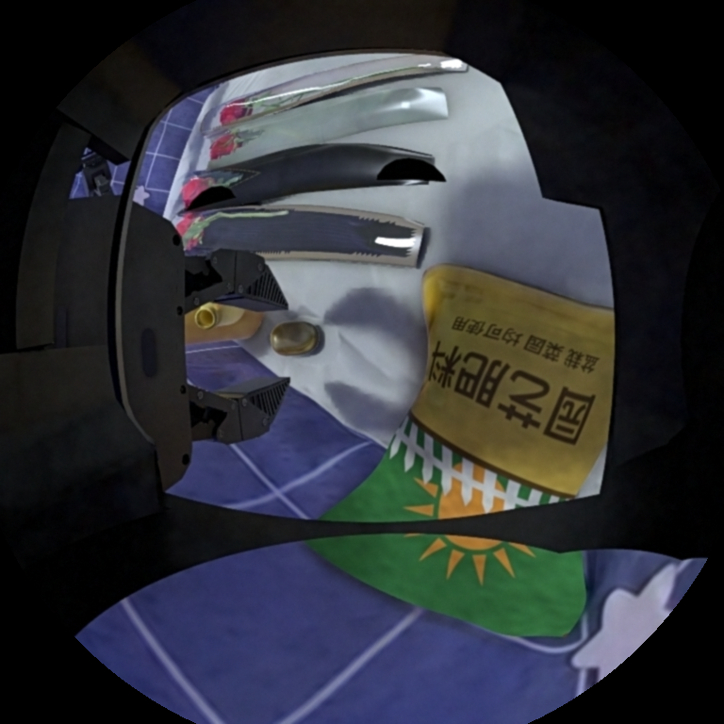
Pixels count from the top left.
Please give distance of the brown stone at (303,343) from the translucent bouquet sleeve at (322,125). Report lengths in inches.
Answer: 9.2
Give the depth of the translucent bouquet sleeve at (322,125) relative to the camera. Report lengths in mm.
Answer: 211
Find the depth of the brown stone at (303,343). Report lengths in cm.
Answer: 23.9
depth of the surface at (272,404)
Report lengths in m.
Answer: 0.173
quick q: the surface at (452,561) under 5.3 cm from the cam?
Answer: No.
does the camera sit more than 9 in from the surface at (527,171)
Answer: No.
